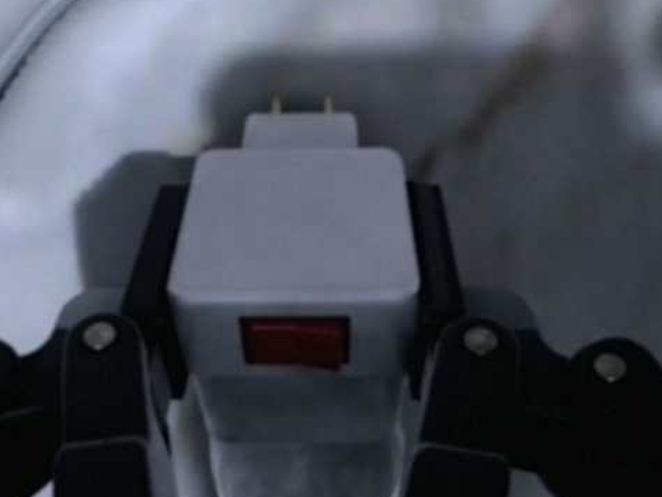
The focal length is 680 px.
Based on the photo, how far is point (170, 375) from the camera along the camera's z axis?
0.365ft

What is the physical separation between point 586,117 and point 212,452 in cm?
13.5

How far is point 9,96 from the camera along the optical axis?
15.7 cm

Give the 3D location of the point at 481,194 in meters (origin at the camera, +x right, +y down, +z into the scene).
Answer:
(0.042, -0.015, 0.187)

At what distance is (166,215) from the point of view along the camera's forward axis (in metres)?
0.120

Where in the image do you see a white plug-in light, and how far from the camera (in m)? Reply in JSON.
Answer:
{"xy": [324, 253], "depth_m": 0.112}

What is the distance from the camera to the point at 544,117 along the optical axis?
0.593 feet

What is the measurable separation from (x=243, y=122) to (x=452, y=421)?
10.7 cm

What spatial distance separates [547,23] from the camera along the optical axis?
0.558 ft

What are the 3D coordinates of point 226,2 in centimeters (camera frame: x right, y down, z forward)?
(-2.6, -5.9, 15.6)

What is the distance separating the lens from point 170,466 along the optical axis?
10.1 centimetres

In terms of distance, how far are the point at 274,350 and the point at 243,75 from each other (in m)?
0.081

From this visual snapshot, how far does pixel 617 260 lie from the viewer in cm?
20.4

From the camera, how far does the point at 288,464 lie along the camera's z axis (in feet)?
0.478

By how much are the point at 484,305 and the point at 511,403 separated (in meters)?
0.023
